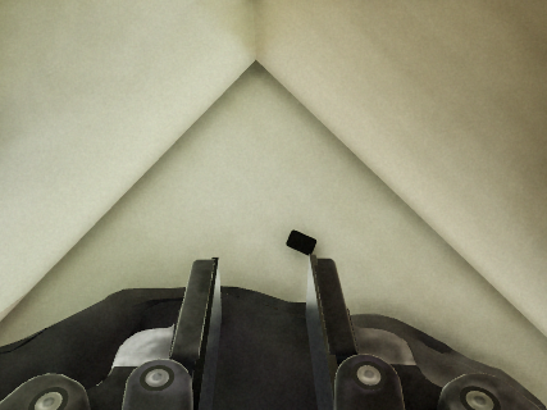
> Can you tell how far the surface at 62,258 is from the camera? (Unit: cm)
19.4
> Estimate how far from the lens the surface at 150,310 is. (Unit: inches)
6.1
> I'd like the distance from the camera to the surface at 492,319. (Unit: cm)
19.6
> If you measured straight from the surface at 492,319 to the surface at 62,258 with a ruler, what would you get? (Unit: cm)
18.5
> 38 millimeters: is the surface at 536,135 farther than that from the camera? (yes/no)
Yes
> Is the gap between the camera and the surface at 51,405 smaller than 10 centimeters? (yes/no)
Yes
